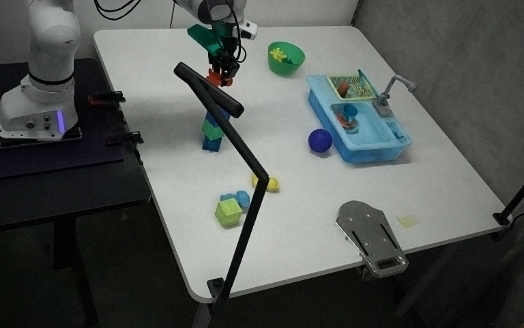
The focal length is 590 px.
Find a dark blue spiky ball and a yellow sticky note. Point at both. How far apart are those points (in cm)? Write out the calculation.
Dark blue spiky ball: pixel (323, 141), depth: about 199.6 cm
Yellow sticky note: pixel (400, 214), depth: about 194.1 cm
Gap in the image plane: about 34.9 cm
Depth gap = 199.6 - 194.1 = 5.5 cm
Total distance = sqrt(gap in the image plane^2 + depth gap^2) = sqrt(34.9^2 + 5.5^2) = 35.3 cm
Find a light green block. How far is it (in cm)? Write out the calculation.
Location: (230, 206)
Opposite edges: (221, 200), (235, 223)
Span in pixels = sqrt((235 - 221)^2 + (223 - 200)^2) = 27 px
Physical span: about 8.1 cm
Depth = focal length * physical span / span in pixels = 590 * 8.1 / 27 = 177.0 cm
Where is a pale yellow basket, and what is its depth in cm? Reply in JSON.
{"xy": [366, 97], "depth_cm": 217.6}
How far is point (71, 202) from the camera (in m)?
1.50
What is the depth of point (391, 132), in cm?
208.2
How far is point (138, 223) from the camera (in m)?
2.57
